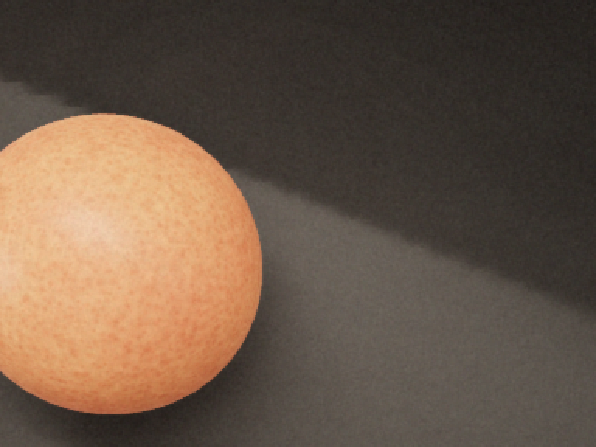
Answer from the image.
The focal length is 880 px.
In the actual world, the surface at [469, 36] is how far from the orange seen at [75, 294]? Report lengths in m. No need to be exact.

0.16

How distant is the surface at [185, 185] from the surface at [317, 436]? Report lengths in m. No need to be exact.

0.09

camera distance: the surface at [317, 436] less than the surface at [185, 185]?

No.

